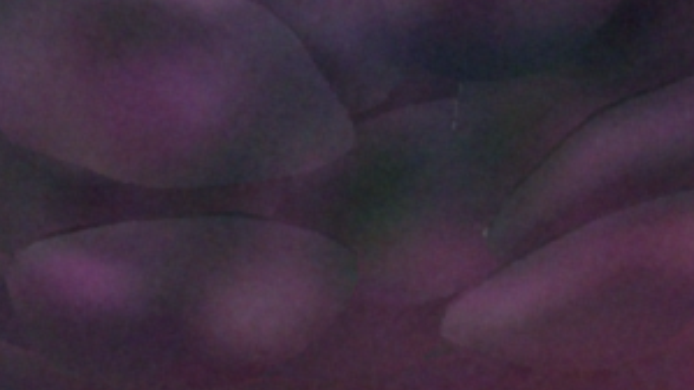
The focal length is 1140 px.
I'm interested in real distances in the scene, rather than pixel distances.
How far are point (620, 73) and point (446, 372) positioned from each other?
0.075 meters

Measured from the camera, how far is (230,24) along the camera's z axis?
0.153 m

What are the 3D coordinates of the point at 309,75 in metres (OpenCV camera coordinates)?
(-0.005, -0.016, 0.156)

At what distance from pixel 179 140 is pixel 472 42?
0.043 meters

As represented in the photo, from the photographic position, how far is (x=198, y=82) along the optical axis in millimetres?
158

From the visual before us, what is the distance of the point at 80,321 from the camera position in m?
0.183

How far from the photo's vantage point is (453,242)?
186mm

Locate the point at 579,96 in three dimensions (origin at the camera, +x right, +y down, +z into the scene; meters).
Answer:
(0.034, -0.014, 0.167)

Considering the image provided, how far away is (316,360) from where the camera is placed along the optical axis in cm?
20.2

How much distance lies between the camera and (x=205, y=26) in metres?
0.153

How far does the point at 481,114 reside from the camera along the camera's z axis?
16.7cm

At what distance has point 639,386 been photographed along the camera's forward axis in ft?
0.667

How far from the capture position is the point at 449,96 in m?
0.165

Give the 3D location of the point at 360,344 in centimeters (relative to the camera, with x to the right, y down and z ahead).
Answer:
(0.2, 2.6, 20.0)
